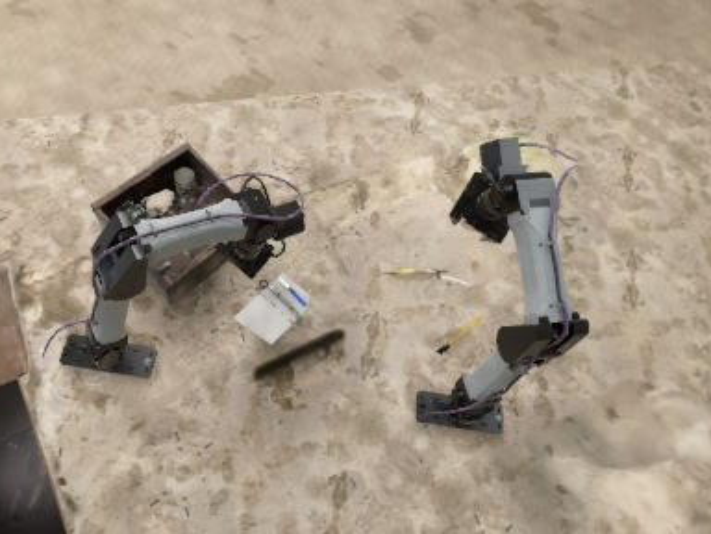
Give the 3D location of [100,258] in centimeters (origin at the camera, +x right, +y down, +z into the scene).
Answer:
(-40.7, -1.4, 80.0)

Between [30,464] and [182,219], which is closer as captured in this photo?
[182,219]

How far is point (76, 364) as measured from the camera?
1090 millimetres

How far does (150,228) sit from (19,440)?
1.928ft

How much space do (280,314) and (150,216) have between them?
39.6 centimetres

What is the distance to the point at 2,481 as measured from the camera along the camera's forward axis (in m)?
0.970

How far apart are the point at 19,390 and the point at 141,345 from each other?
261mm

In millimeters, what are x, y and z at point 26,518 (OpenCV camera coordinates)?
(-633, 484, 952)

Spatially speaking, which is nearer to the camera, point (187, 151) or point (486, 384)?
point (486, 384)

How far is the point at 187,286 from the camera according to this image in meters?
1.191

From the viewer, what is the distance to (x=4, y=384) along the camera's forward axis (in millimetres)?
1045

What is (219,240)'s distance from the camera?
878mm

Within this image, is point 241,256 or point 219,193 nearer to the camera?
point 241,256

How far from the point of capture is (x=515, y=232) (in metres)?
0.863

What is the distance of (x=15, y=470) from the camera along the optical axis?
0.983 m

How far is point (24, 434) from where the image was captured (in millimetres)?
1012

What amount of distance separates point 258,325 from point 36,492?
557mm
